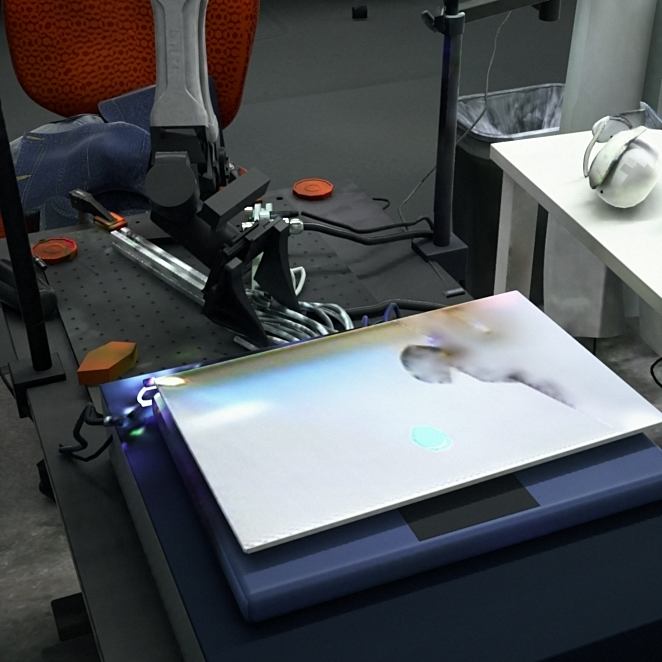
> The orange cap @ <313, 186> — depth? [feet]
approximately 5.6 ft
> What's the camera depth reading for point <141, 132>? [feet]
approximately 6.3 ft
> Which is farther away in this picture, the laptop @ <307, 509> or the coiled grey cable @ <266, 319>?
the coiled grey cable
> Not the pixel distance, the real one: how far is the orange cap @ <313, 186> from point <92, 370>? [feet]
approximately 1.9 ft
